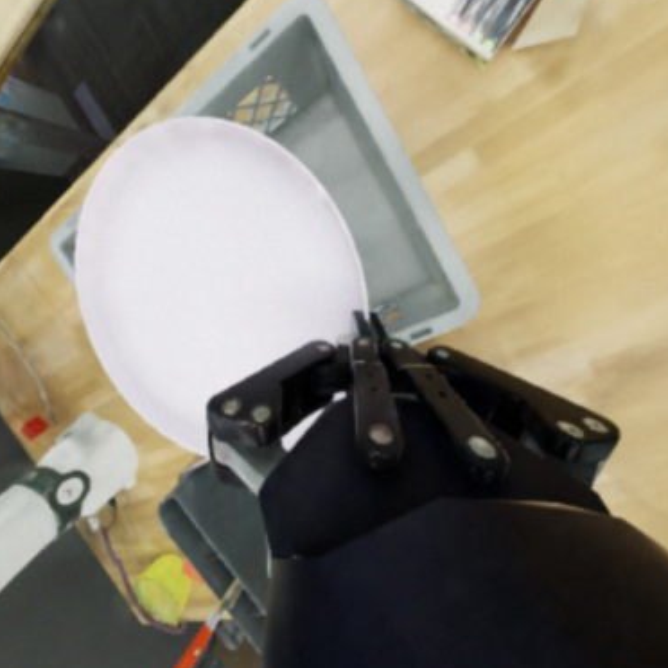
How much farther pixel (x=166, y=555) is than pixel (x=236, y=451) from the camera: 58.5 centimeters.
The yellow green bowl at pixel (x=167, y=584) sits 61.9 centimeters from the camera.
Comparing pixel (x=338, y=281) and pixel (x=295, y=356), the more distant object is pixel (x=338, y=281).
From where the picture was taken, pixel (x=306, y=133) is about 29.9 centimeters away.
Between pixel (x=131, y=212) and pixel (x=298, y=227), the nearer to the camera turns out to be pixel (x=298, y=227).
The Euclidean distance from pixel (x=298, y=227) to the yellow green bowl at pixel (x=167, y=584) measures 78.6 centimeters.
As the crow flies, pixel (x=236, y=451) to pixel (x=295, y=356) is 4.1 centimeters.
